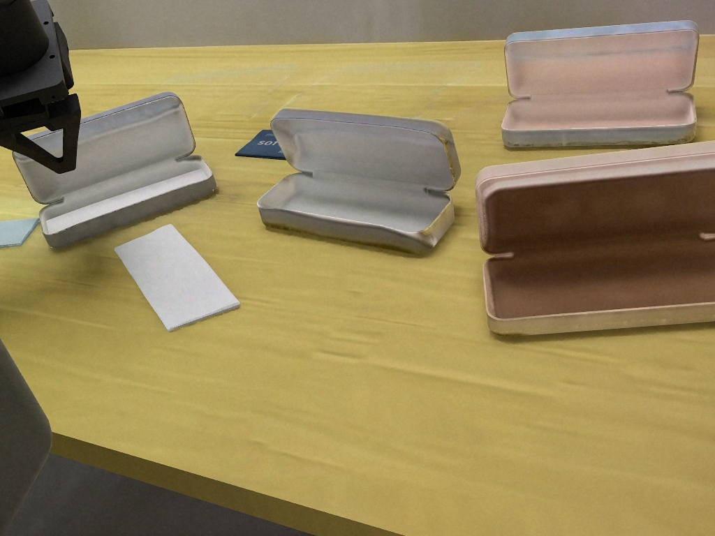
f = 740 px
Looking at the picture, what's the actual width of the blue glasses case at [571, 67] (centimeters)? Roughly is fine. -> About 10 cm.
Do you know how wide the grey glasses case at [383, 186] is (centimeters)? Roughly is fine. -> About 10 cm.
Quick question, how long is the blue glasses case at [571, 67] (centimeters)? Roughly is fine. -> About 16 cm.
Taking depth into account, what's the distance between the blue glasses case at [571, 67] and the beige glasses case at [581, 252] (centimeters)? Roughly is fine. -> About 25 cm.
